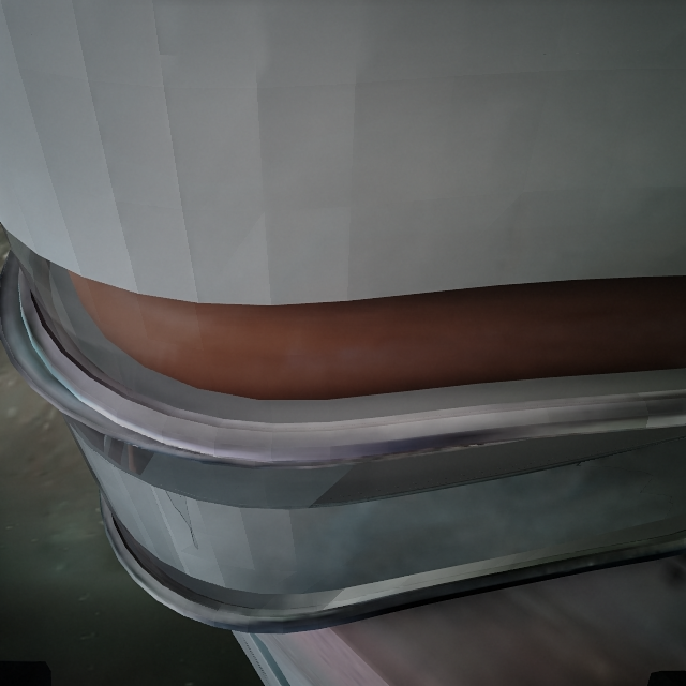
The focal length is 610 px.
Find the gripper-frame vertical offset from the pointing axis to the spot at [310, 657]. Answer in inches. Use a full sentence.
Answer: The up/down offset of the spot at [310, 657] from the tool axis, in gripper coordinates, is 1.0 inches down.
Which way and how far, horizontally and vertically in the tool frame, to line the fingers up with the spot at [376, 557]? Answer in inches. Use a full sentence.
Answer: In gripper coordinates, pointing the fingers straight at the spot at [376, 557] calls for a shift of 0.2 inches right and 0.5 inches up.
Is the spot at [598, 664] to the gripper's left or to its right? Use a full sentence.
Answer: The side of the gripper that the spot at [598, 664] is on is the right.
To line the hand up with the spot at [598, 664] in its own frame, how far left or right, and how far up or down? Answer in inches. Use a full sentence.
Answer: The alignment correction needed for the spot at [598, 664] in the gripper's frame is 1.9 inches right and 0.5 inches down.
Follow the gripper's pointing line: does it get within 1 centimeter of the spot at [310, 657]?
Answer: No
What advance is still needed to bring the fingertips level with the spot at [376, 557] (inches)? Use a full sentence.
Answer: Ignoring sideways offset, the spot at [376, 557] is ahead of the fingertips along the gripper's axis by 0.8 inches.
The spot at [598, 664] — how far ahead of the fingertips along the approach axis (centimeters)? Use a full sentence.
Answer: The along-axis distance from the fingertips to the spot at [598, 664] works out to 3.4 centimeters.
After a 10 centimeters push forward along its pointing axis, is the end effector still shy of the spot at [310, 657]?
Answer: No
